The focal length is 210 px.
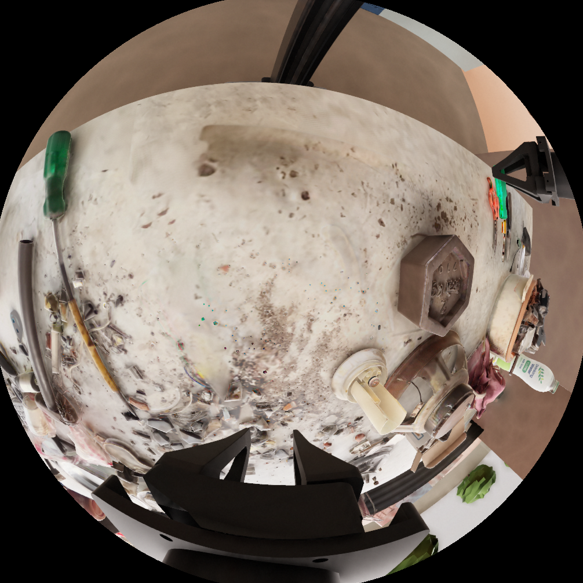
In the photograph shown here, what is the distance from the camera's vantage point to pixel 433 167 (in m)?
0.170

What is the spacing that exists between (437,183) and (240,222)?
0.224m

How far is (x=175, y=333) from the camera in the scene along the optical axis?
0.502 feet

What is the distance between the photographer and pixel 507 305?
0.824 feet

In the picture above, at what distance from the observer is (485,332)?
30.7 cm

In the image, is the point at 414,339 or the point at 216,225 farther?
the point at 414,339

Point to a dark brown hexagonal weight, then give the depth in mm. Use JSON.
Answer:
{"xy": [426, 300], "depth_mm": 160}

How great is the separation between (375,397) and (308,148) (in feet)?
0.787

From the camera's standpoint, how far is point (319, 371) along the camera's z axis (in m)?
0.200

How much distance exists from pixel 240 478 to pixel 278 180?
202 millimetres

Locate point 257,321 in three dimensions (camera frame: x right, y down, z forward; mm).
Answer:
(-29, 25, 168)

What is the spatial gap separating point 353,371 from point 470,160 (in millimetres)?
347

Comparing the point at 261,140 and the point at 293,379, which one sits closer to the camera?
the point at 261,140

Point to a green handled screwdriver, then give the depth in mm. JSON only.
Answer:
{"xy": [109, 378], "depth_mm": 138}

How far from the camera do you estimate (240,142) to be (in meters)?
0.125

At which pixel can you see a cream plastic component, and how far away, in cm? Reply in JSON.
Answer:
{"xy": [354, 372], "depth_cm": 18.9}

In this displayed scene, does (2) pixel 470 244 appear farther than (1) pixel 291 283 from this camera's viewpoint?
Yes

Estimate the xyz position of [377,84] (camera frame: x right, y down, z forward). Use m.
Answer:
(0.546, -1.309, 0.745)

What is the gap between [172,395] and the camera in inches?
6.61

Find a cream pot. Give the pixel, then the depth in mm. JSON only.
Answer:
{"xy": [506, 316], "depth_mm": 250}

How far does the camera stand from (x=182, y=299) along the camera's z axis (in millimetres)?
148
